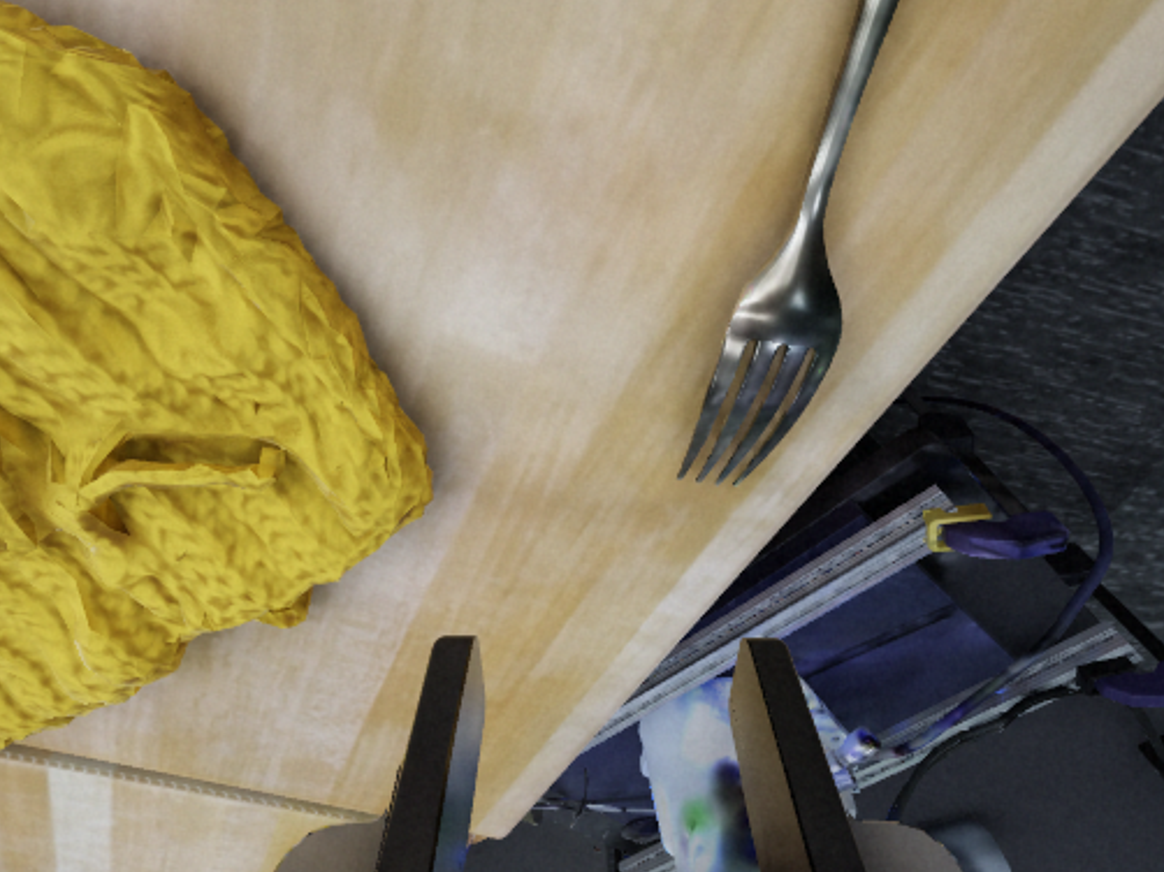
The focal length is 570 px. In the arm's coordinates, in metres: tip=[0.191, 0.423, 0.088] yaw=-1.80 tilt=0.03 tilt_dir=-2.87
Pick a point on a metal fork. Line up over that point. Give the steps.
Metal fork: pixel (794, 309)
Going straight down, the gripper lands at: (594, 429)
Error right in the image ≈ 0.045 m
Error up in the image ≈ 0.041 m
Image right, in the arm's axes = (cos(yaw), sin(yaw)) = (cos(-1.80), sin(-1.80)) = (-0.227, -0.974)
Image up, in the arm's axes = (-sin(yaw), cos(yaw)) = (0.974, -0.227)
Move = error right × image right + error up × image up = 0.045 × (-0.227, -0.974) + 0.041 × (0.974, -0.227) = (0.030, -0.053) m
Goal = tip + move = (0.191, 0.423) + (0.030, -0.053) = (0.221, 0.370) m
Length of the move = √(0.030² + (-0.053)²) = 0.061 m
Already lined up (within 0.02 m)? 0.061 ≥ 0.02, so no
